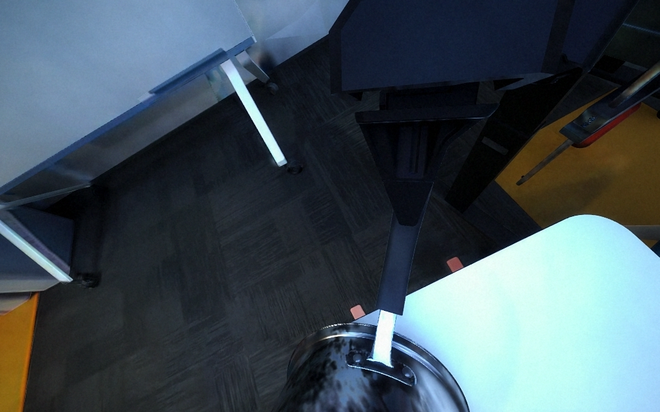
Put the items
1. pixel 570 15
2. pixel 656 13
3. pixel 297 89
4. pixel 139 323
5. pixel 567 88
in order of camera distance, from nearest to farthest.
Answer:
pixel 570 15, pixel 656 13, pixel 567 88, pixel 139 323, pixel 297 89

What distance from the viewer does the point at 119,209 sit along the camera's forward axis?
1.39m

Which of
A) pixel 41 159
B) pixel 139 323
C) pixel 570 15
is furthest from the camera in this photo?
pixel 139 323

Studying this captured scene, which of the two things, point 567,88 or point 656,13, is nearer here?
point 656,13

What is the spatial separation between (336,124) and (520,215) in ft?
2.96

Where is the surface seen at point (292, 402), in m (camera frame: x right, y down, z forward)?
(-0.026, 0.138, 0.154)

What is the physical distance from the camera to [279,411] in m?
0.16

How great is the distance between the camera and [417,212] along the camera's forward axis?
0.448ft

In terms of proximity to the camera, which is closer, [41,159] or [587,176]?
[587,176]

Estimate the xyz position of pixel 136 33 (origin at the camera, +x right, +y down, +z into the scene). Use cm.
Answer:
(-62.9, -56.0, 71.3)

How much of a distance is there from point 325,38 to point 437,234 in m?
1.43

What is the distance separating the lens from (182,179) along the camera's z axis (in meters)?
1.34

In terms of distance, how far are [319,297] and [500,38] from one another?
945 millimetres

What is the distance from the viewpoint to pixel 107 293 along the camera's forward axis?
1.19 metres

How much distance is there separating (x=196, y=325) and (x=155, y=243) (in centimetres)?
55.1

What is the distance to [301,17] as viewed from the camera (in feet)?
4.34

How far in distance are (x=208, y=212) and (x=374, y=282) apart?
0.94 m

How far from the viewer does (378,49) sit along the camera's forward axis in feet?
0.21

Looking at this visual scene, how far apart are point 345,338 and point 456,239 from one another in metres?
0.80

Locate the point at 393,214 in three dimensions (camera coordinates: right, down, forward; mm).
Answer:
(54, 7, 187)

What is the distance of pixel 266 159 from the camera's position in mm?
1225

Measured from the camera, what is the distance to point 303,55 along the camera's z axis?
57.24 inches

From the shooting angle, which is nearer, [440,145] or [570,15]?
[570,15]
